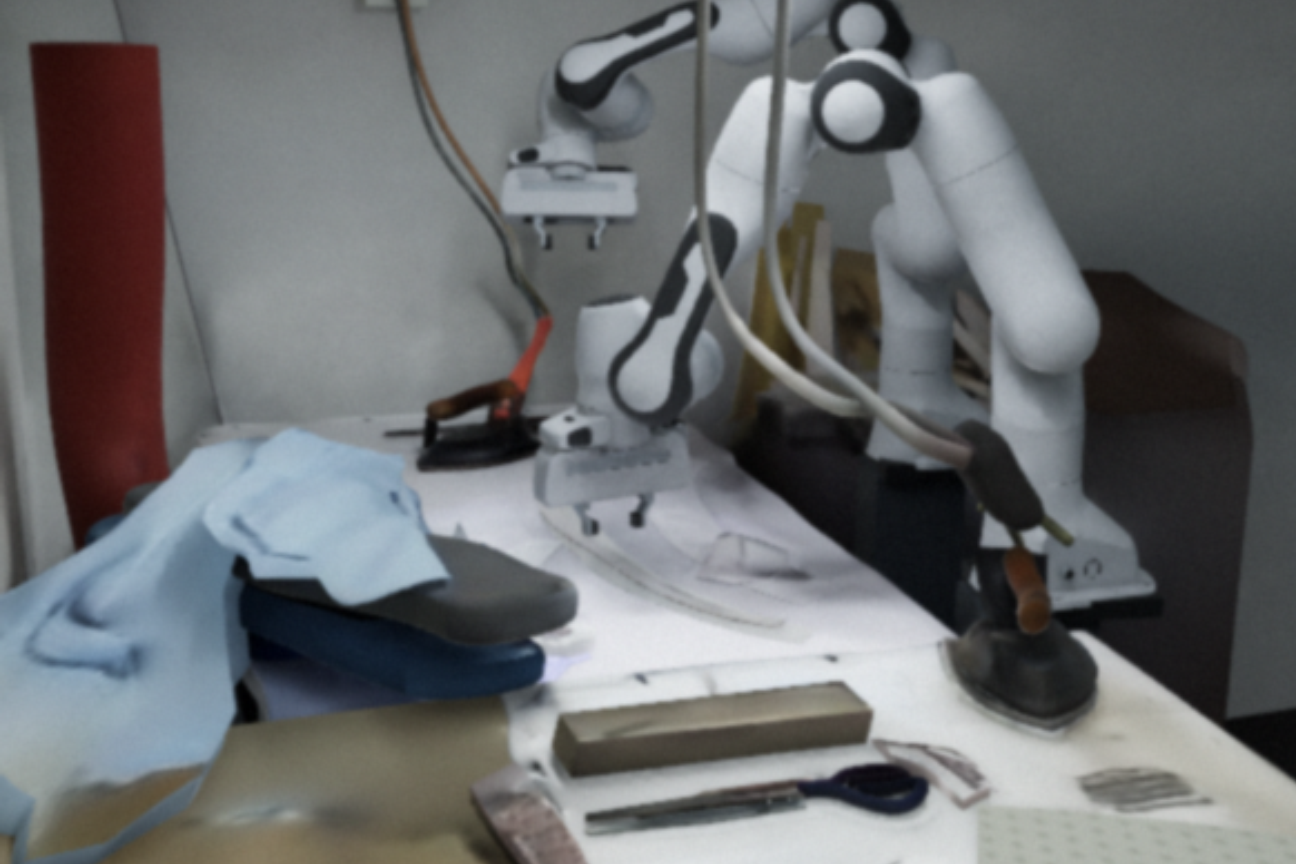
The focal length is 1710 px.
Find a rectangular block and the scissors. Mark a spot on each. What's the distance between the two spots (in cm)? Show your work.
Rectangular block: pixel (747, 724), depth: about 149.0 cm
Scissors: pixel (867, 782), depth: about 144.6 cm
Gap across the image: about 11.2 cm
Depth gap = 149.0 - 144.6 = 4.4 cm
Distance = sqrt(gap across the image^2 + depth gap^2) = sqrt(11.2^2 + 4.4^2) = 12.0 cm
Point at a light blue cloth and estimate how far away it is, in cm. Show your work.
Pixel: (299, 519)
Edge pixels: (219, 489), (427, 544)
Apparent size = sqrt((427 - 219)^2 + (544 - 489)^2) = 215 px
Actual size: about 22.4 cm
Depth = focal length * actual size / apparent size = 1710 * 22.4 / 215 = 178.2 cm
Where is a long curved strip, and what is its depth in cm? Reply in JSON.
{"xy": [800, 631], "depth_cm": 194.6}
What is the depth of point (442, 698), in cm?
159.9
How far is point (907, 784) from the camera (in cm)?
144.5
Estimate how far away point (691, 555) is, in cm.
219.3
